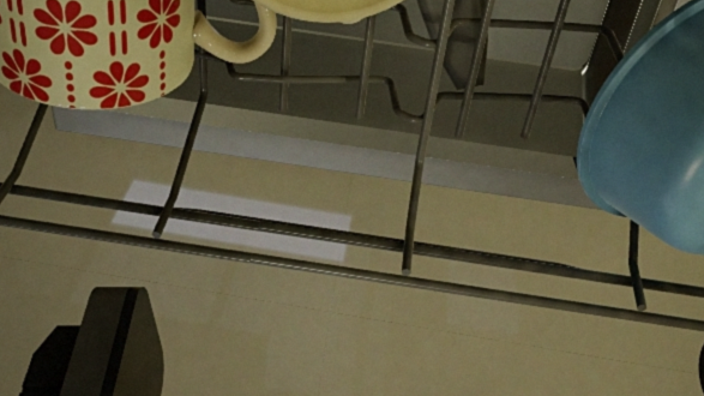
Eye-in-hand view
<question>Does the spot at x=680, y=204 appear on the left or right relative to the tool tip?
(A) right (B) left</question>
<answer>A</answer>
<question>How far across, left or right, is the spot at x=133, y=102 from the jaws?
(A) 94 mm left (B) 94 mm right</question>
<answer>A</answer>
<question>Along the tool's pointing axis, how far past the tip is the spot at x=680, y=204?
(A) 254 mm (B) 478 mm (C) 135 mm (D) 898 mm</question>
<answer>C</answer>
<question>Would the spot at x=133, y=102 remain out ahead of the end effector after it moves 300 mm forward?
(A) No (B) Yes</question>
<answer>A</answer>
